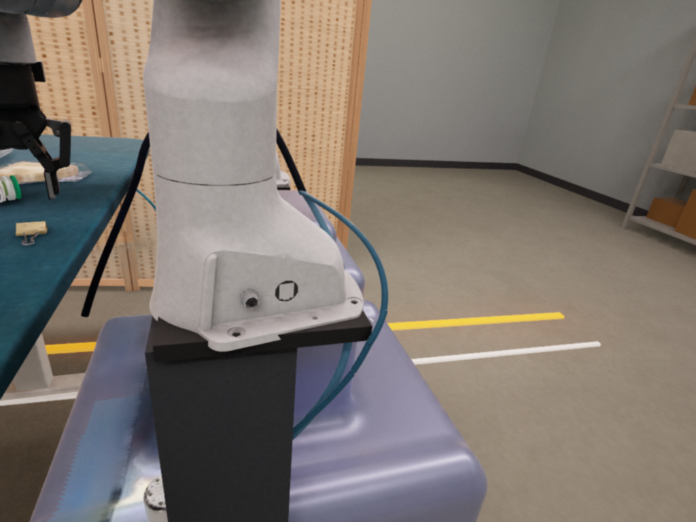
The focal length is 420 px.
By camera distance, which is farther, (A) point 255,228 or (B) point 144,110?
(B) point 144,110

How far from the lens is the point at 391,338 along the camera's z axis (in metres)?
1.050

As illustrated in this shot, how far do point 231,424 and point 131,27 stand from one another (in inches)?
59.56

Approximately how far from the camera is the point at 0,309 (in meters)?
0.415

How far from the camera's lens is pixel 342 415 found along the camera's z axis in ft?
2.552

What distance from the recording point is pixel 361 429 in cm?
77.4

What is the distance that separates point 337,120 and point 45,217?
141.4 centimetres

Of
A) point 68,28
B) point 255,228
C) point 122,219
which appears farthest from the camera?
point 68,28

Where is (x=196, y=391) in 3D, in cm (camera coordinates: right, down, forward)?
(-15.0, 12.8, 41.4)

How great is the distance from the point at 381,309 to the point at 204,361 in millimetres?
179

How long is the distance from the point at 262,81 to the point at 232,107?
0.036m

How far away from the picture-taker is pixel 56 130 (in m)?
0.552

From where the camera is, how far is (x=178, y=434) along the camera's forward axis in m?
0.431

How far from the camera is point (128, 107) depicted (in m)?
1.536

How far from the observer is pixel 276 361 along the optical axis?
426 mm

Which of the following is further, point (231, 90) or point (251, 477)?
point (251, 477)

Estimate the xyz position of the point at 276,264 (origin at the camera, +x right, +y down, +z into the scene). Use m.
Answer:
(-0.067, 0.003, 0.390)

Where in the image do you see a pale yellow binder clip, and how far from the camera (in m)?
(28, 229), 0.575 m
